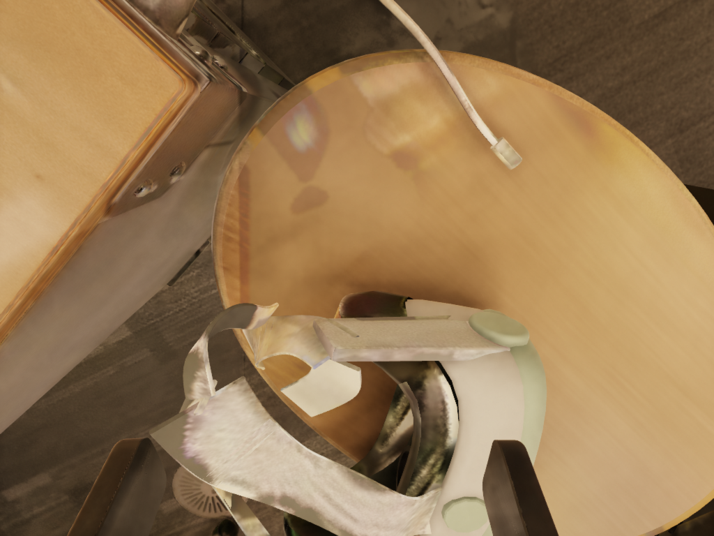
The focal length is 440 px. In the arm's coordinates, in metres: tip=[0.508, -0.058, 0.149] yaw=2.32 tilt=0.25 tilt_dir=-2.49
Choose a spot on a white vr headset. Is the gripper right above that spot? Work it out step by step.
White vr headset: at (482, 392)
Going straight down, the gripper lands at: (336, 253)
Gap right in the image ≈ 0.073 m
Gap up in the image ≈ -0.048 m
Image right, in the arm's axes = (cos(yaw), sin(yaw)) = (cos(2.32), sin(2.32)) = (-0.681, 0.732)
Image up, in the arm's axes = (-sin(yaw), cos(yaw)) = (-0.732, -0.681)
Move = gap right × image right + gap up × image up = 0.073 × (-0.681, 0.732) + (-0.048) × (-0.732, -0.681) = (-0.015, 0.086) m
New position = tip + move = (0.508, -0.058) + (-0.015, 0.086) = (0.493, 0.028) m
Length of the move = √((-0.015)² + 0.086²) = 0.087 m
Lined up (within 0.02 m)? 0.087 ≥ 0.02, so no
